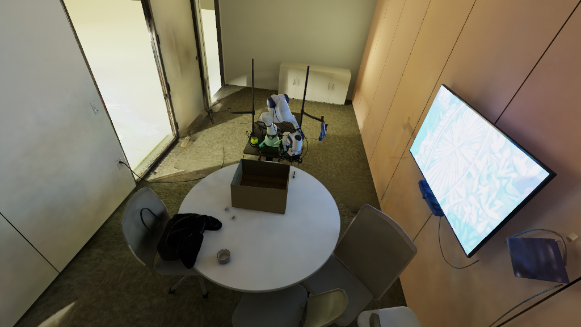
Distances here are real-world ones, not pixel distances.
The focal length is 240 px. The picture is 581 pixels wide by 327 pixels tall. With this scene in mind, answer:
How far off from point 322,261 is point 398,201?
1.43 meters

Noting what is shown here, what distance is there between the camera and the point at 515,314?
1.24 m

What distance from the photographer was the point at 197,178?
11.024 ft

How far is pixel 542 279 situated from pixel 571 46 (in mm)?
1096

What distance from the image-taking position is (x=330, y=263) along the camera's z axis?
6.728ft

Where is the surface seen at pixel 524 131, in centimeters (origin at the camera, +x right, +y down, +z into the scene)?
(129.2, -17.7, 132.6)

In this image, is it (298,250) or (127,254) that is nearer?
(298,250)

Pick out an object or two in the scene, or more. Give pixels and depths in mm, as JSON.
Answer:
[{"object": "cardboard box", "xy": [264, 183], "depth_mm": 2354}, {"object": "black cloth", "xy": [192, 230], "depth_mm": 1764}]

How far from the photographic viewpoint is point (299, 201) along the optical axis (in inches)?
87.53

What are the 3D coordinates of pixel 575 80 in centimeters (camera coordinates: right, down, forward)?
(131.6, -38.4, 110.9)

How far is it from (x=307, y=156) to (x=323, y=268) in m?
2.25

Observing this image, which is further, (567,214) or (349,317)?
(349,317)

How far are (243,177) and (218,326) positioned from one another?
50.13 inches

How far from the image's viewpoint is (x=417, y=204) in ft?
7.65

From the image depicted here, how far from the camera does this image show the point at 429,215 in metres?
2.10

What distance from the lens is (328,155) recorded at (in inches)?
161.20

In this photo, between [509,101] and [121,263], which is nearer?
[509,101]

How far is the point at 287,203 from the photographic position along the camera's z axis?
7.176 feet
